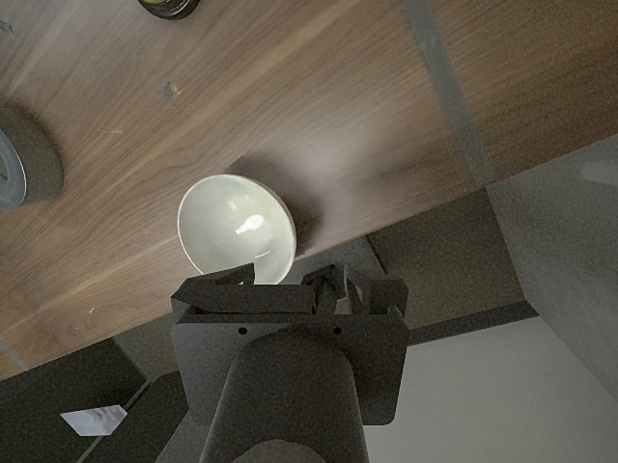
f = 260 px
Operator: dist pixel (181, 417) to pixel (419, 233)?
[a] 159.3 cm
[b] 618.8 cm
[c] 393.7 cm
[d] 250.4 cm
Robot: [a] 159.3 cm
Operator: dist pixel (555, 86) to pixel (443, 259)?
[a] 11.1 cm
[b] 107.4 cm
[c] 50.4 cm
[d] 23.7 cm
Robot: [b] 107.4 cm
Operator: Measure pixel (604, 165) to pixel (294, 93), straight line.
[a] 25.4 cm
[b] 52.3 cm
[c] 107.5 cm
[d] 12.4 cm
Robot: [b] 52.3 cm
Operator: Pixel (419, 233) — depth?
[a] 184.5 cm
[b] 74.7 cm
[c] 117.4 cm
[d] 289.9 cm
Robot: [c] 117.4 cm
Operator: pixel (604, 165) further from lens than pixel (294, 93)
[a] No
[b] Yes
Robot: [b] Yes
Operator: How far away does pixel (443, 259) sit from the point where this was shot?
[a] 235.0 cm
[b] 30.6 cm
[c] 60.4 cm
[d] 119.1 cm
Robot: [d] 119.1 cm
